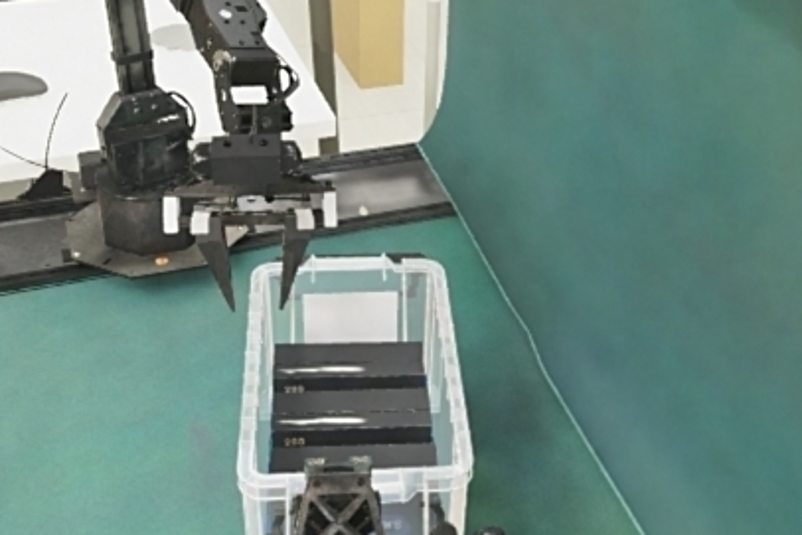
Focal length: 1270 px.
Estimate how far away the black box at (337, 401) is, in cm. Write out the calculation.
True size ≈ 14.2 cm
Edge pixels: (272, 403), (430, 399)
Size in pixels = √((430 − 272)² + (403 − 399)²) = 158 px
Depth = focal length × true size ÷ size in pixels = 1270 × 14.2 ÷ 158 = 114.1 cm
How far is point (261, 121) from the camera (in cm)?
112.3
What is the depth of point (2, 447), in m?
1.247
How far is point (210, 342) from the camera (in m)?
1.405
